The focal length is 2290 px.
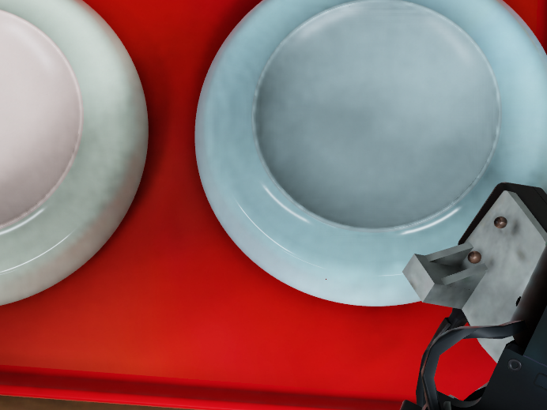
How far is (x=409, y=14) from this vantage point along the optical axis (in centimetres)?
114.0

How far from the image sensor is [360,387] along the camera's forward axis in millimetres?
1113

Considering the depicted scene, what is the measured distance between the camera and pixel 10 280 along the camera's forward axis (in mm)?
1114

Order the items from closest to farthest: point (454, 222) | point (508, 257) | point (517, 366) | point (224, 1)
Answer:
point (517, 366)
point (508, 257)
point (454, 222)
point (224, 1)

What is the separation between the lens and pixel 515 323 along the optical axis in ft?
2.74

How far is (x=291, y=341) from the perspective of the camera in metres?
1.12

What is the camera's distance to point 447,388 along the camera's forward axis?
111.3 cm

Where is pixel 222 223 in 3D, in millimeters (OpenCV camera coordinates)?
(-25, 9, 1133)

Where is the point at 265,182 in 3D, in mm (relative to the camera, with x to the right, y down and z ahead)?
(-4, -11, 1119)

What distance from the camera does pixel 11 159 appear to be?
3.698ft

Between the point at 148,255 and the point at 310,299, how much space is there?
8.3 centimetres

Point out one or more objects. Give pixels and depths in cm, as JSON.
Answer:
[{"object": "light blue plate", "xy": [361, 73], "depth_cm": 113.3}]

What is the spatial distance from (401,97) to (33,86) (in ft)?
0.60

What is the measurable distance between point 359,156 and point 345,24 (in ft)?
0.23

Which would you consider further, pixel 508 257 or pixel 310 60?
pixel 310 60

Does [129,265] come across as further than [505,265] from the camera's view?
Yes

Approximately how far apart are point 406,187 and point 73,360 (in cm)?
18.3

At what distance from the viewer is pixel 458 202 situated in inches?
43.54
